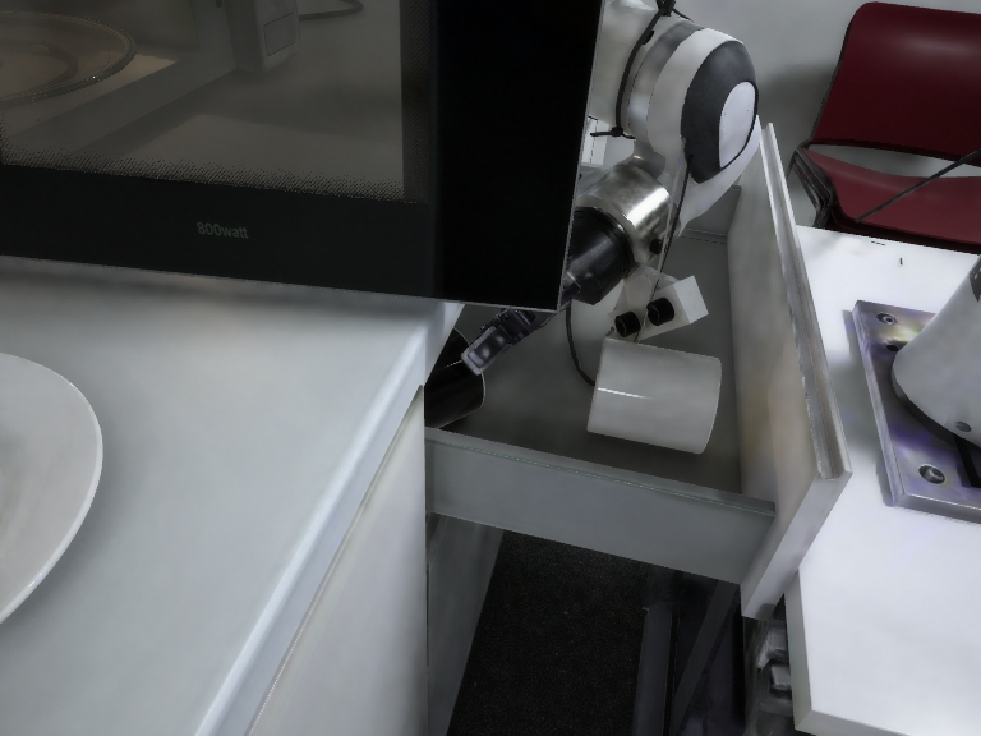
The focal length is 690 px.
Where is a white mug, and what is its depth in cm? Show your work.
Pixel: (654, 404)
Edge pixels: (595, 384), (716, 407)
Apparent size = √((716 - 595)² + (407 - 384)²) = 123 px
Physical size ≈ 9.5 cm
Depth = focal length · physical size / apparent size = 690 · 9.5 / 123 = 53.3 cm
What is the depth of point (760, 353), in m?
0.59
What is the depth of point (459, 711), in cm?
109.8
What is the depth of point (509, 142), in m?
0.32
